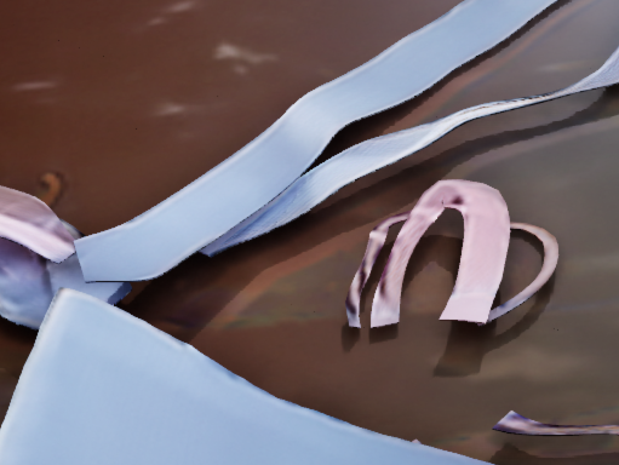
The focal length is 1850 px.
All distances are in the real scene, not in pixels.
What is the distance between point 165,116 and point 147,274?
53mm

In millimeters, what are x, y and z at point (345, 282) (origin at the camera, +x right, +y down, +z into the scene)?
(7, 10, 370)

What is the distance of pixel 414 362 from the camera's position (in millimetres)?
357

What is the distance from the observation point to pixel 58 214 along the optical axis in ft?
1.265

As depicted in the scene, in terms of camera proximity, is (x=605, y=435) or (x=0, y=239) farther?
(x=0, y=239)

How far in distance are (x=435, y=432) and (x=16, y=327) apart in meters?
0.087

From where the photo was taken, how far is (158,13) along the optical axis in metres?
0.418

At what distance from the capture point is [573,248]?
0.370 m

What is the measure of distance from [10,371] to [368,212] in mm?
79

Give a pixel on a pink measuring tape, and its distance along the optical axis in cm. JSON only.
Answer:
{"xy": [46, 240], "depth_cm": 36.5}

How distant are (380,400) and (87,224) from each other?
0.075 m

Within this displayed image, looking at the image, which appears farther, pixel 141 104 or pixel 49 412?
pixel 141 104

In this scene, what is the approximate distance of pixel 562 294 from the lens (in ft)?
1.194

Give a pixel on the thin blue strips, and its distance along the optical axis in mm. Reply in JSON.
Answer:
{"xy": [245, 194], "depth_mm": 374}

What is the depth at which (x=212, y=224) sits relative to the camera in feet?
1.209

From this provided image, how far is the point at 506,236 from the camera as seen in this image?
0.364m

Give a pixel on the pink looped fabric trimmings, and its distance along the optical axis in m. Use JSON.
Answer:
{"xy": [473, 294], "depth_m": 0.358}

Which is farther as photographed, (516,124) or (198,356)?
(516,124)

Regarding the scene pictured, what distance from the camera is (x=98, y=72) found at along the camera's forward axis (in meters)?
0.409

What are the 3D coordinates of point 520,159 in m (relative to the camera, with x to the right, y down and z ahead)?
(0.044, -0.015, 0.385)
